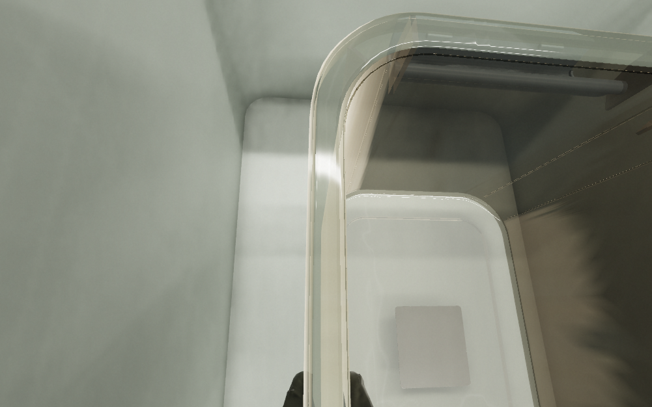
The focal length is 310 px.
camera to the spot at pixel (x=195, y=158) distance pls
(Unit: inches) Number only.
5.6
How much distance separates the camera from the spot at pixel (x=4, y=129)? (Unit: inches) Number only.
2.2
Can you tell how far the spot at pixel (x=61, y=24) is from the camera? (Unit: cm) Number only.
6.7
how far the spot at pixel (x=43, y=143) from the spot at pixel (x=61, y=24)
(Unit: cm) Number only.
2.7
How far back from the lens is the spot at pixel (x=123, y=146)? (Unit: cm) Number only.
8.9
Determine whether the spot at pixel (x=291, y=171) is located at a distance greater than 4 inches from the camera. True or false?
true
